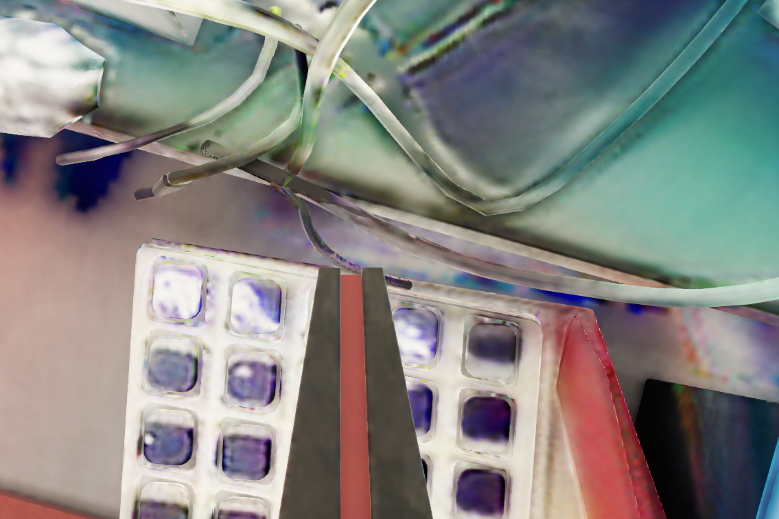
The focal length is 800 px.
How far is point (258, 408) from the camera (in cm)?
66.5
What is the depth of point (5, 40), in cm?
31.3
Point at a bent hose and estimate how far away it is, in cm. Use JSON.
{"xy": [318, 83], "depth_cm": 28.6}
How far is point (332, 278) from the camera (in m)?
0.17
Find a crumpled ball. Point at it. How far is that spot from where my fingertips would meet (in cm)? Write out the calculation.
Where the fingertips would meet: pixel (350, 317), depth ≈ 17.5 cm
Crumpled ball: pixel (44, 62), depth ≈ 31.2 cm
Forward = object depth - fingertip depth = 31.2 - 17.5 = 13.7 cm
Right of the fingertips ≈ -11.8 cm
Down from the fingertips ≈ -9.2 cm
Distance = √(forward² + right² + down²) = √(13.7² + (-11.8)² + (-9.2)²) = 20.3 cm
